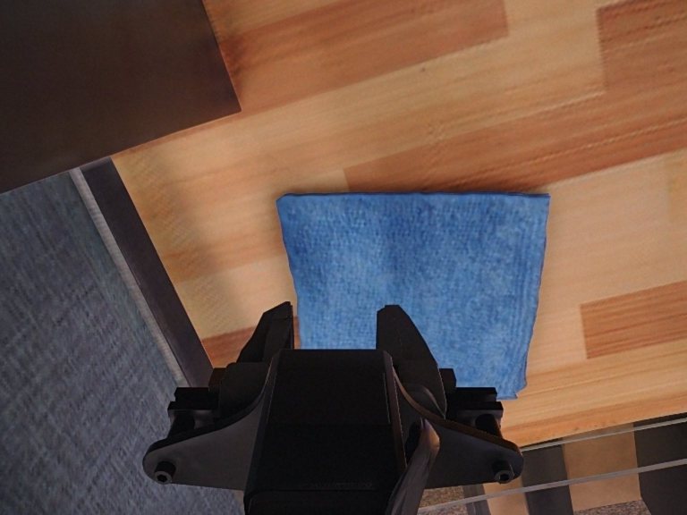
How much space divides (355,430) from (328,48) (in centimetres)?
14.4

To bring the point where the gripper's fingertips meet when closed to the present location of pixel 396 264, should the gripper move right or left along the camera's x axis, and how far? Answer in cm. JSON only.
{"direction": "right", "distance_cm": 2.6}

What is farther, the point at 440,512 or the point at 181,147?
the point at 440,512

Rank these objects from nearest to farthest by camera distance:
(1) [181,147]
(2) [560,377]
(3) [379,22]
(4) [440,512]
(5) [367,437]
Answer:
(5) [367,437] → (3) [379,22] → (1) [181,147] → (2) [560,377] → (4) [440,512]

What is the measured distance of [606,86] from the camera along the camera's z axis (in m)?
0.195

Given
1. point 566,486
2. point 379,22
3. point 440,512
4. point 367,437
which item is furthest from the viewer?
point 440,512

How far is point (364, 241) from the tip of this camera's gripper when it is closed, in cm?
4.2

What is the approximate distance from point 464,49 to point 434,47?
11mm

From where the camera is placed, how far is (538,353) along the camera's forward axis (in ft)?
0.797

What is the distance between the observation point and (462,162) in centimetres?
20.8

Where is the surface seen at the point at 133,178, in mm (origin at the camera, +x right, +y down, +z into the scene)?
(-87, -33, 216)

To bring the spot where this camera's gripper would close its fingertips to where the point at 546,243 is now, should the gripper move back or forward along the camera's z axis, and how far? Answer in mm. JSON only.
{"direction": "forward", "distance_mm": 22}

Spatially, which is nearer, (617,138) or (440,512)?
(617,138)

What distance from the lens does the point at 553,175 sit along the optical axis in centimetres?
20.9

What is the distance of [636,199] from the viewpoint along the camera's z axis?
0.694ft

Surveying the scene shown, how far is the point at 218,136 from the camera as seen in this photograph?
8.18 inches

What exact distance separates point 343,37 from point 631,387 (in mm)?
206

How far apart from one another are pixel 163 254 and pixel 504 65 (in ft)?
0.523

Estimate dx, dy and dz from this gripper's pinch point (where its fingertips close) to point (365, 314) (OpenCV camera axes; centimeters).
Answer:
(1.3, -0.4, 3.3)

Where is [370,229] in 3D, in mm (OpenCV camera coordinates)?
(11, -12, 214)

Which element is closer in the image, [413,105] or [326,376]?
[326,376]

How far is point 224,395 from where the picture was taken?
0.484 ft

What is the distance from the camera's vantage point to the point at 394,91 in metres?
0.198

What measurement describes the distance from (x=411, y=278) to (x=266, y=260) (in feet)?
0.208

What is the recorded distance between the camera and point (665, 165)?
0.675ft

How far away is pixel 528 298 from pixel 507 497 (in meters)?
0.656

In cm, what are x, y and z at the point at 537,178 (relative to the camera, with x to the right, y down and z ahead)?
(7.8, -3.2, 21.0)
